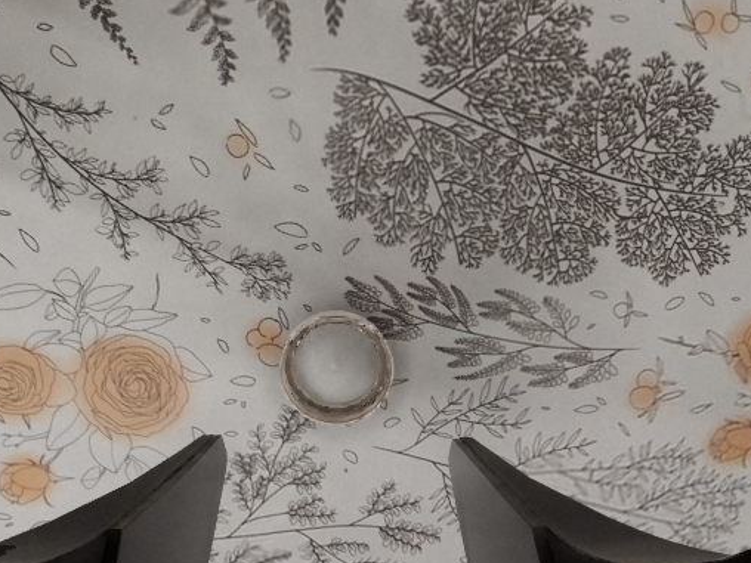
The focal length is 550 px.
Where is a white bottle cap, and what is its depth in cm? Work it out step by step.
Pixel: (343, 367)
Edge pixels: (335, 310), (335, 425)
Apparent size = 425 − 310 = 115 px
Real size ≈ 4.2 cm
Depth = focal length × real size ÷ apparent size = 550 × 4.2 ÷ 115 = 20.1 cm
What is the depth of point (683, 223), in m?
0.197
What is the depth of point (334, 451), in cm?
21.1
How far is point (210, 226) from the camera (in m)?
0.188
